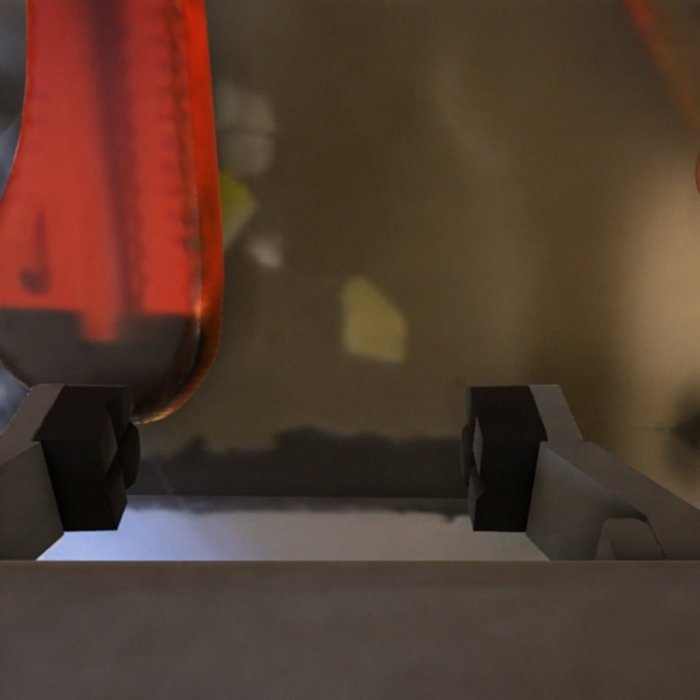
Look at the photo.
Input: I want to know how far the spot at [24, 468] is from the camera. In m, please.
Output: 0.109
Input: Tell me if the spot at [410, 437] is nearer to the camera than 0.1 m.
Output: No
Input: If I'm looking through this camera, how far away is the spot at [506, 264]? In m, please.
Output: 0.143
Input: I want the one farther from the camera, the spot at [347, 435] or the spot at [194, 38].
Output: spot at [347, 435]
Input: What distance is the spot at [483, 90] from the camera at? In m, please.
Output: 0.136
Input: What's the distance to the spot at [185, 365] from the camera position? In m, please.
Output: 0.133
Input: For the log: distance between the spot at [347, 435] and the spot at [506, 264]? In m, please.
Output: 0.045
